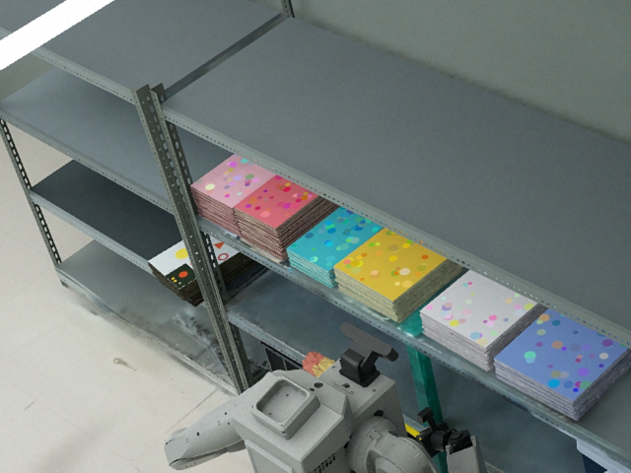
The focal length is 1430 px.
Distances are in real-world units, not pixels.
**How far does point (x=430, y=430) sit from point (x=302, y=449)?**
0.82 m.

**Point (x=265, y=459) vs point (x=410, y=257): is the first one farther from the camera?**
Nope.

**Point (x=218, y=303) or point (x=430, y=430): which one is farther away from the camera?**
Point (x=218, y=303).

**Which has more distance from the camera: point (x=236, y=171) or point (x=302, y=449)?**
Point (x=236, y=171).

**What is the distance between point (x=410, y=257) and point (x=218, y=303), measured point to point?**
1.01 m.

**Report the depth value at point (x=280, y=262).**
4.62 m.

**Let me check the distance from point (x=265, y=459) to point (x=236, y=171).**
1.47 m.

